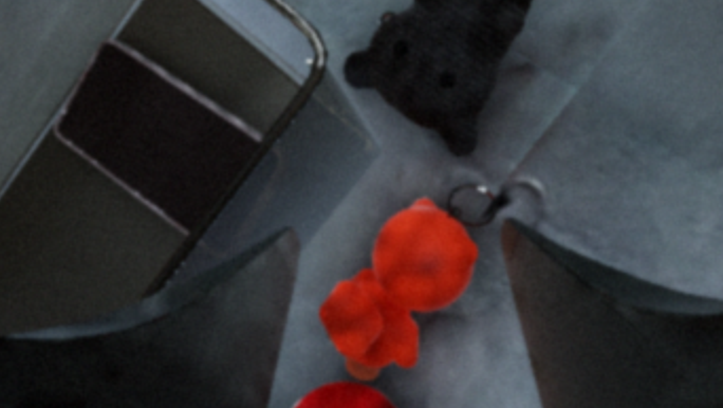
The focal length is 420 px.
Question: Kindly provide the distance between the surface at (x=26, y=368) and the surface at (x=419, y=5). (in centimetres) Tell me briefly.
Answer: 16.3 cm

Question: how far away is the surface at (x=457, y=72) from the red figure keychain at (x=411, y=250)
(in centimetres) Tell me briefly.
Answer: About 7.6 cm apart.

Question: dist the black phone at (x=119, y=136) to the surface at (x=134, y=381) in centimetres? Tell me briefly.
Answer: They're about 21.9 cm apart.

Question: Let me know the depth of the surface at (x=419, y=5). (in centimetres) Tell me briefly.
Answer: Close to 16.5 cm.

